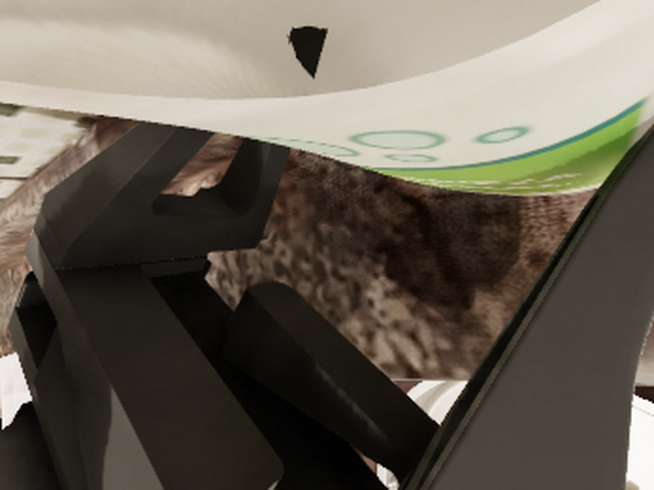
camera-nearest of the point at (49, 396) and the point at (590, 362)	the point at (590, 362)
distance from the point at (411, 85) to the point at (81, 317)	7 cm
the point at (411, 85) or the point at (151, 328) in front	the point at (411, 85)
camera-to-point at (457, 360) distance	17 cm
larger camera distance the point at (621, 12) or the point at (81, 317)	the point at (81, 317)
